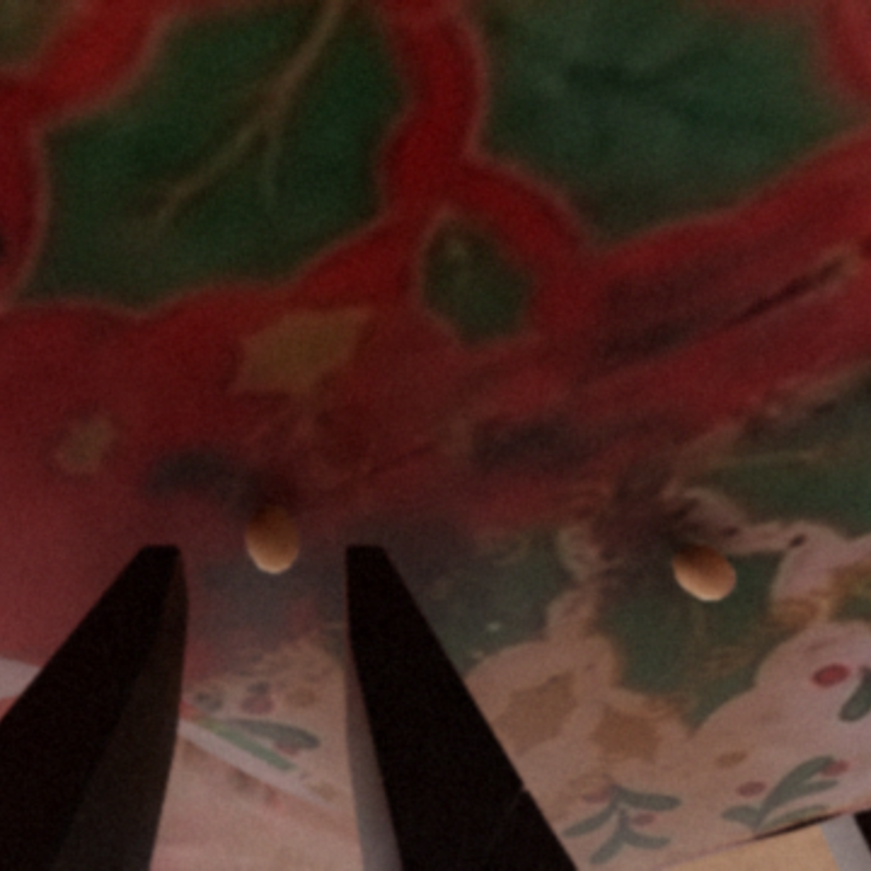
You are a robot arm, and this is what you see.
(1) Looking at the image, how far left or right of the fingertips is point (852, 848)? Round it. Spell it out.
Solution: Right twenty-four centimetres
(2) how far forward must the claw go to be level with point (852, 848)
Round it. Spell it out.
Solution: Twelve centimetres
